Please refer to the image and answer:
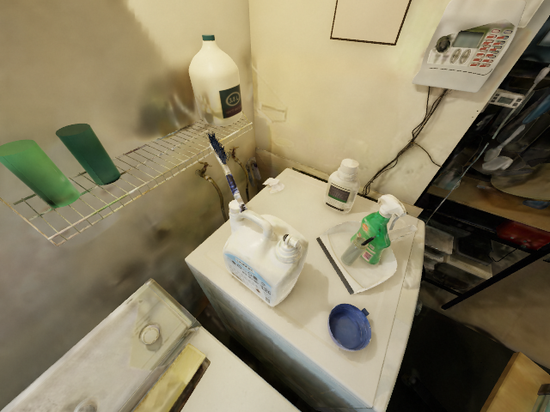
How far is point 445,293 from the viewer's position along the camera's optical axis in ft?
5.41

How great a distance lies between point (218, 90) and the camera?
699 mm

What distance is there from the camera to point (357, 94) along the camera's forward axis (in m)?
0.81

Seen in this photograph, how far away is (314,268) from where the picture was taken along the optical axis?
2.262 ft

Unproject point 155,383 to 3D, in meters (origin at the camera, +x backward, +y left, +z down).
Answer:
(-0.535, 0.315, 0.470)

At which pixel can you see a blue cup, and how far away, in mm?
(340, 321), 572 mm

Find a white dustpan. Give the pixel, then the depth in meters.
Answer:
(335, 242), 0.761 meters

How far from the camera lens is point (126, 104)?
0.61 metres

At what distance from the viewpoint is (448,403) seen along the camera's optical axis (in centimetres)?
119.3

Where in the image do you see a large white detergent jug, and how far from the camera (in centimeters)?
(257, 245), 50.5 centimeters

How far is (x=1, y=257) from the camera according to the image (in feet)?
1.67

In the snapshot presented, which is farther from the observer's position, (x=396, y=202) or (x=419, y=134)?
(x=419, y=134)

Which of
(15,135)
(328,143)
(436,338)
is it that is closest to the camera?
(15,135)

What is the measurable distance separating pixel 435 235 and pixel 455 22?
4.016ft

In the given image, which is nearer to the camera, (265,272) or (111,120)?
(265,272)

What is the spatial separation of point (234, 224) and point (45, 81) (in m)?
0.54

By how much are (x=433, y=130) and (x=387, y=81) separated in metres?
0.25

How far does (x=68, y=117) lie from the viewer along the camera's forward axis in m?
0.51

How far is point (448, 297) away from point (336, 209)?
5.067 ft

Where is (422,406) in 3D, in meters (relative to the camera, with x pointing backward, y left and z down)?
(-1.185, -0.863, 1.175)
